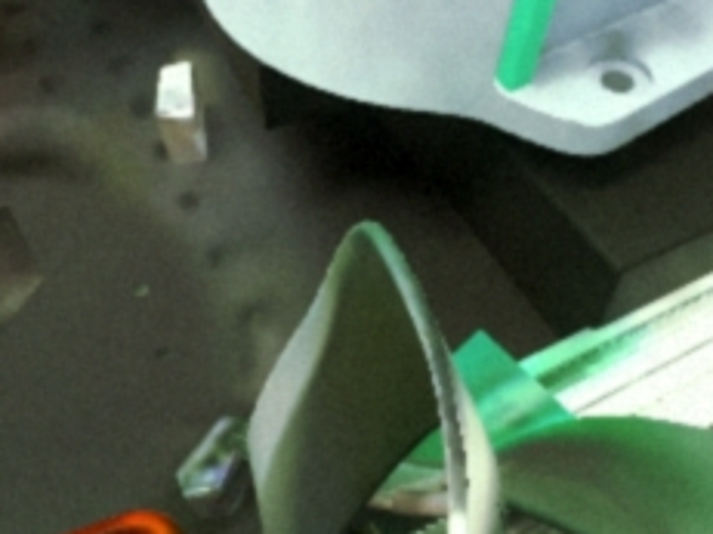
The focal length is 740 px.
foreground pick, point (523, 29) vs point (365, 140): point (523, 29)
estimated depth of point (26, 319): 22.4 cm
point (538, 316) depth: 22.3 cm
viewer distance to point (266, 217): 24.9 cm
